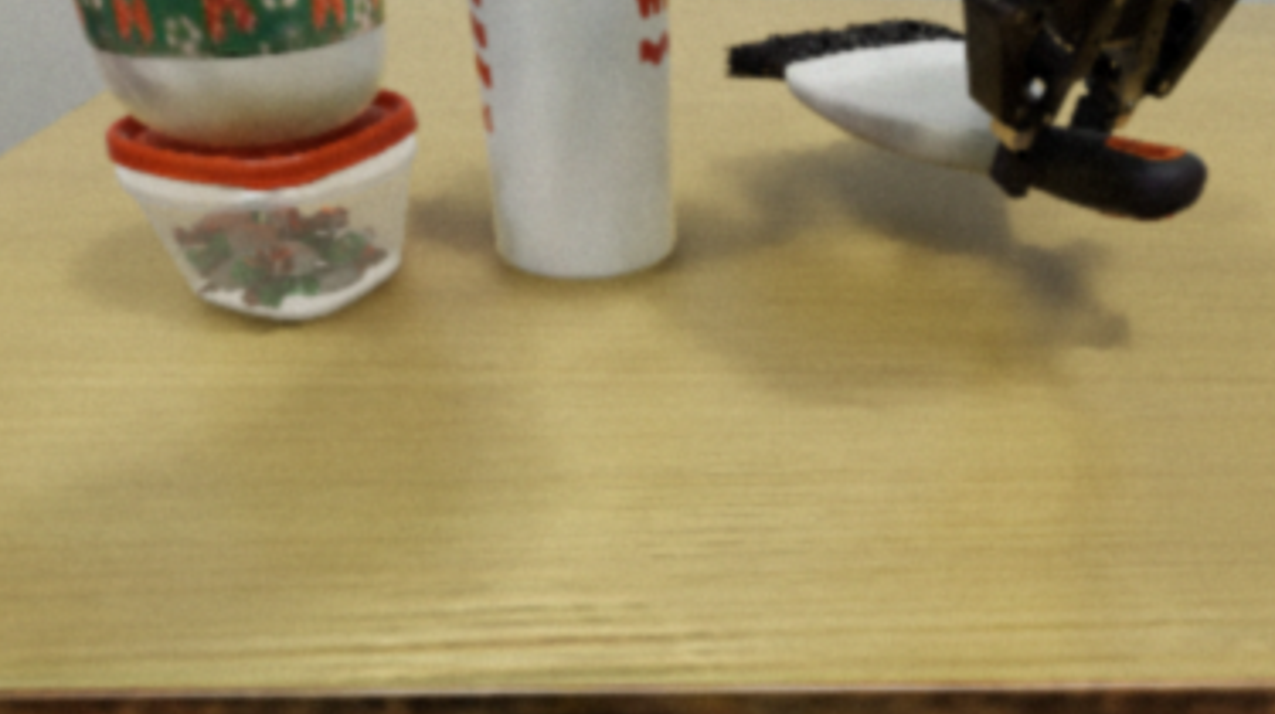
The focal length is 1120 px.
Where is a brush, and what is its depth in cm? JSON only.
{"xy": [882, 62], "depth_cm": 59.6}
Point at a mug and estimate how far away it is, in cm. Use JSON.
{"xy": [277, 45], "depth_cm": 43.5}
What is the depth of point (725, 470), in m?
0.419
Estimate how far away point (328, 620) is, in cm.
34.7
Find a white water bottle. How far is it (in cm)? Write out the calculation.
Pixel: (606, 205)
Edge pixels: (472, 28), (669, 19)
Span in the image = √((669 - 472)² + (28 - 19)²) = 197 px
Physical span ≈ 8.7 cm
Distance = focal length × physical span / span in the image = 1120 × 8.7 / 197 = 49.5 cm
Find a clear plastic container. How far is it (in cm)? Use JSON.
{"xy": [283, 253], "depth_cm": 47.9}
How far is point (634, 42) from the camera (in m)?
0.497
